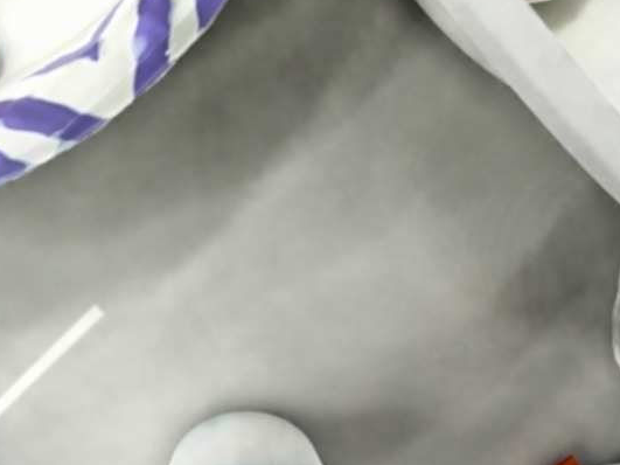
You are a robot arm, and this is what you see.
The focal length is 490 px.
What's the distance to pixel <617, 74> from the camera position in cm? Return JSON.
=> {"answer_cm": 11.1}
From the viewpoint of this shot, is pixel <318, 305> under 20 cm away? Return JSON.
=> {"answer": true}
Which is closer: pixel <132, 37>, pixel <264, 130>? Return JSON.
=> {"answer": "pixel <132, 37>"}
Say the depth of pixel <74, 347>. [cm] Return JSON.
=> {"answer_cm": 9.8}
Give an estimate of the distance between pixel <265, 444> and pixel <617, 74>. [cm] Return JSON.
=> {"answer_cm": 12.6}
